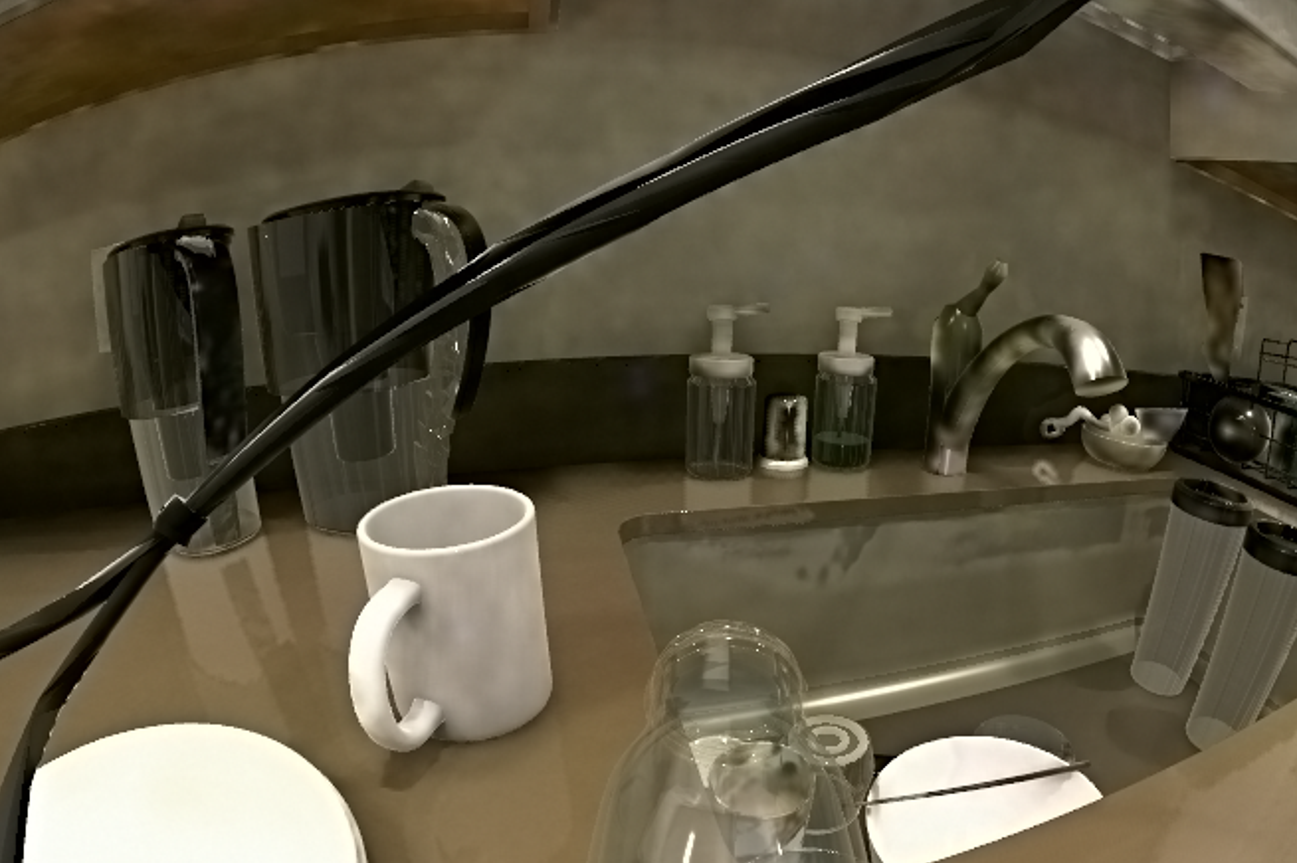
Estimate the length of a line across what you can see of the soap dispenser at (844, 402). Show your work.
Physical size ~ 16.1 cm
Edges: (835, 466), (858, 309)
Size in pixels = sqrt((858 - 835)**2 + (466 - 309)**2) = 159 px
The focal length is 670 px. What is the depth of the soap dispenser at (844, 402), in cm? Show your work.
Depth = focal length * physical size / size in pixels = 670 * 16.1 / 159 = 67.8 cm
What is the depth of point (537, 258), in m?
0.078
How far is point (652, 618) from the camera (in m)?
0.593
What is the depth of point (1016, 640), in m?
0.730
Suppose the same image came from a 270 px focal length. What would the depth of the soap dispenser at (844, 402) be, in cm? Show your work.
Depth = focal length * physical size / size in pixels = 270 * 16.1 / 159 = 27.3 cm
